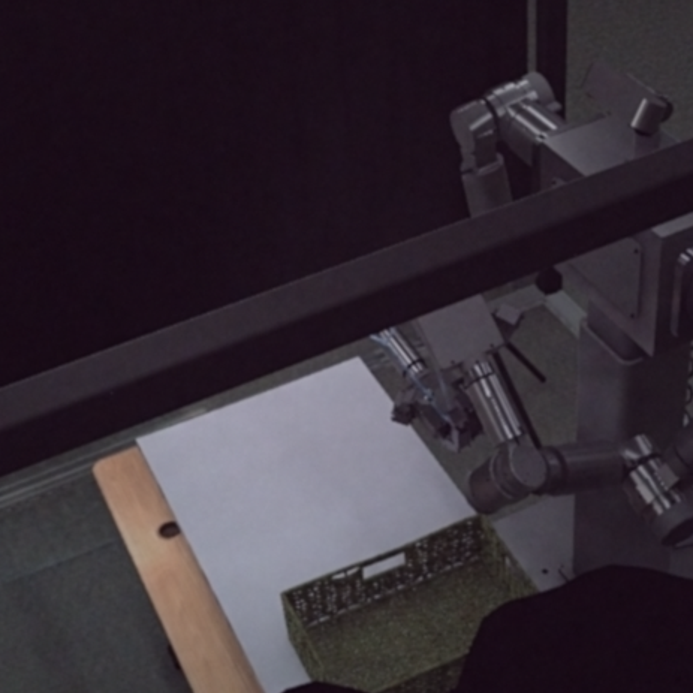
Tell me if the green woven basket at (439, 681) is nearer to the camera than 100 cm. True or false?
False.

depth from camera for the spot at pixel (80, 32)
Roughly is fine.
330 cm.

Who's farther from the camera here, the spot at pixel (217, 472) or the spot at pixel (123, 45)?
The spot at pixel (123, 45).

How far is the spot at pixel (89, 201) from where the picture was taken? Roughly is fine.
355 cm.

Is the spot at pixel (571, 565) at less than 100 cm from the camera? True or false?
False.

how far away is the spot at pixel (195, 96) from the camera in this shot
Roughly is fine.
358 cm.

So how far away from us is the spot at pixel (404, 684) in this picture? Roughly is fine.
216 cm.

